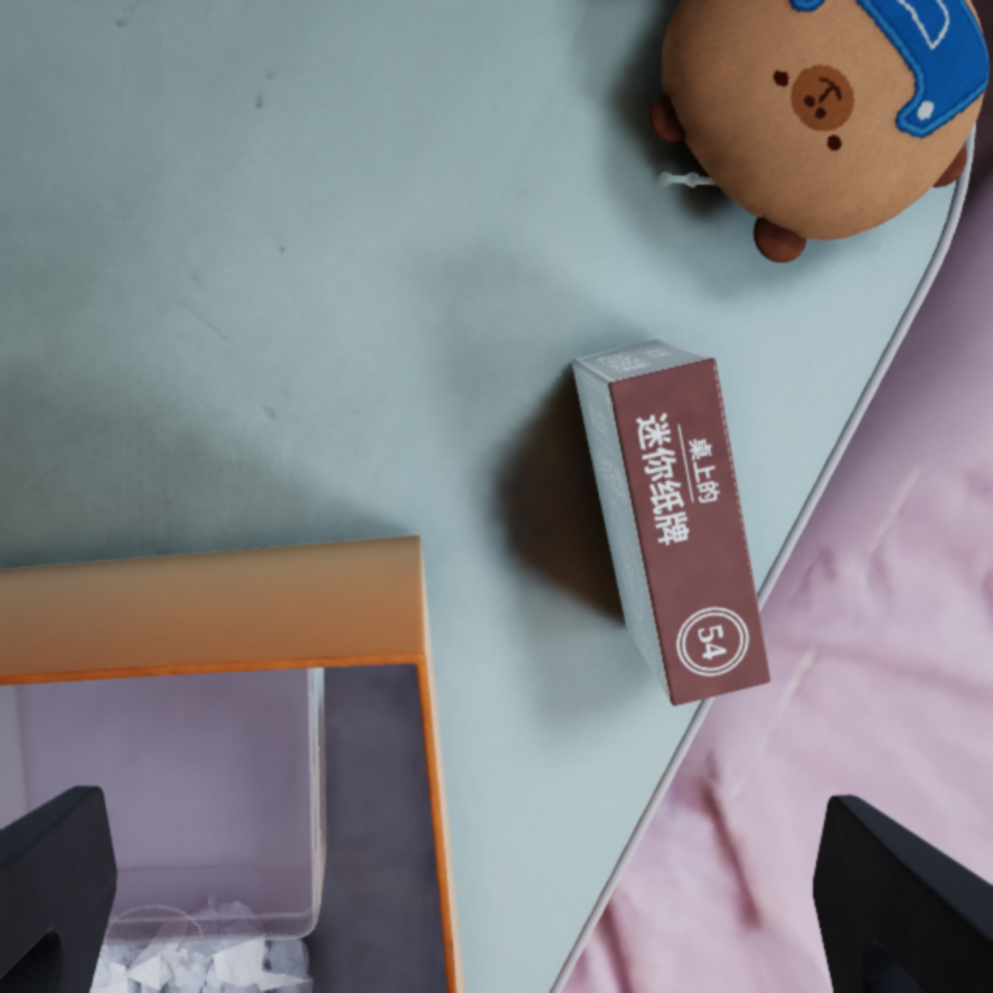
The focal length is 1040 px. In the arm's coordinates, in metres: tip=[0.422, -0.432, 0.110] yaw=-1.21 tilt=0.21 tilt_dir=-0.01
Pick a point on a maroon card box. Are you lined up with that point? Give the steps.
Maroon card box: at (655, 470)
Where the gripper would land: (436, 549)
Offset right in the picture ≈ 0.036 m
Offset up in the picture ≈ 0.026 m
Picture right, in the arm's axes = (cos(yaw), sin(yaw)) = (cos(-1.21), sin(-1.21)) = (0.353, -0.936)
Picture up, in the arm's axes = (-sin(yaw), cos(yaw)) = (0.936, 0.353)
Move = offset right * picture right + offset up * picture up = 0.036 * (0.353, -0.936) + 0.026 * (0.936, 0.353) = (0.037, -0.025) m
Target = tip + move = (0.422, -0.432) + (0.037, -0.025) = (0.459, -0.457) m
Length of the move = sqrt(0.037^2 + (-0.025)^2) = 0.045 m
Lined up (within 0.02 m)? 0.045 >= 0.02, so no
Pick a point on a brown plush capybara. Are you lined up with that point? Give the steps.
Brown plush capybara: at (793, 131)
Where the gripper would land: (436, 549)
Offset right in the picture ≈ 0.060 m
Offset up in the picture ≈ 0.084 m
Picture right, in the arm's axes = (cos(yaw), sin(yaw)) = (cos(-1.21), sin(-1.21)) = (0.353, -0.936)
Picture up, in the arm's axes = (-sin(yaw), cos(yaw)) = (0.936, 0.353)
Move = offset right * picture right + offset up * picture up = 0.060 * (0.353, -0.936) + 0.084 * (0.936, 0.353) = (0.100, -0.027) m
Target = tip + move = (0.422, -0.432) + (0.100, -0.027) = (0.522, -0.459) m
Length of the move = sqrt(0.100^2 + (-0.027)^2) = 0.104 m
Lined up (within 0.02 m)? 0.104 >= 0.02, so no
